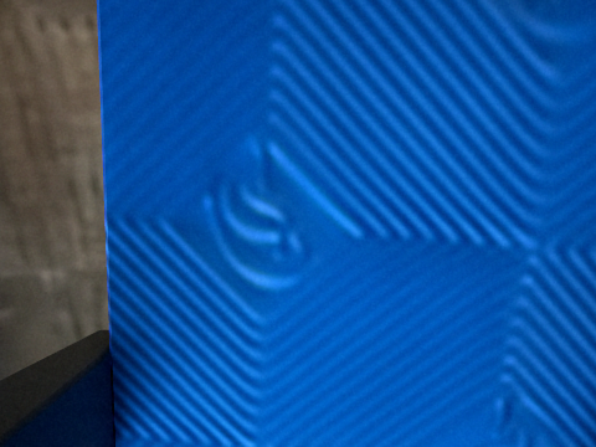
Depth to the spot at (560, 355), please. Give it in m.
0.094

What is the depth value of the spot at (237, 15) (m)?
0.081

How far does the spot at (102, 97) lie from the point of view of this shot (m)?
0.085

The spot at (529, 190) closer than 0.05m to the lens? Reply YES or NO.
NO.

